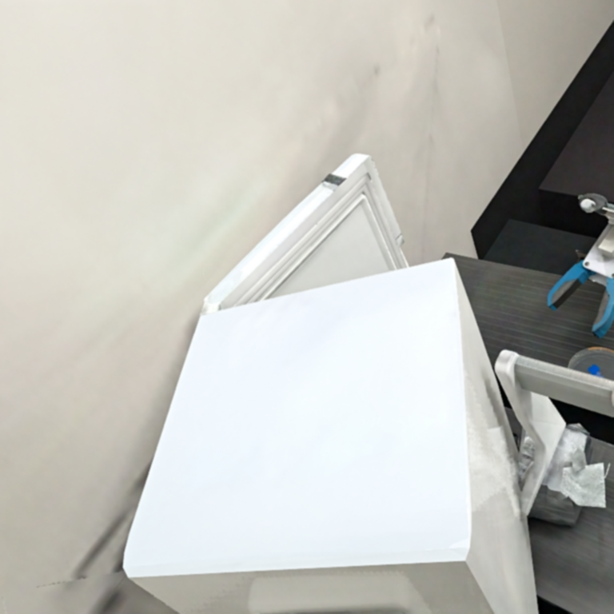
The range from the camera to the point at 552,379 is 67.2 centimeters.
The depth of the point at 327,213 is 91.1 centimeters.
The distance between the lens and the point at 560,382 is 66.8 centimeters.
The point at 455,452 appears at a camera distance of 54.3 centimeters.
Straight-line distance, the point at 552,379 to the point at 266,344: 32.0 centimeters.
